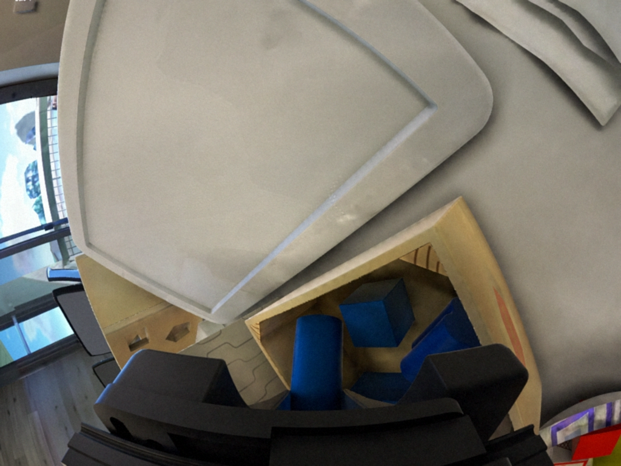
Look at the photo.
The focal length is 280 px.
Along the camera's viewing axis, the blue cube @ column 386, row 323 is 13.3 cm out.
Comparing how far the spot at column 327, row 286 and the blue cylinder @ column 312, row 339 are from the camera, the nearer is the spot at column 327, row 286.
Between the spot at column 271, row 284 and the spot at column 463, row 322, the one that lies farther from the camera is the spot at column 271, row 284.
